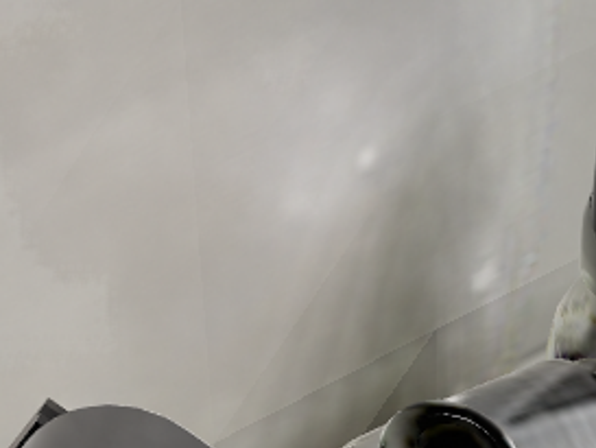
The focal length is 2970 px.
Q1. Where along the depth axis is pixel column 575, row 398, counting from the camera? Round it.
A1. 19 in

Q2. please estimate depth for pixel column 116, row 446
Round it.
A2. 10 in

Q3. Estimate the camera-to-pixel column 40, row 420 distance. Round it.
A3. 10 in

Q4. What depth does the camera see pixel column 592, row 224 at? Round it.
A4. 19 in

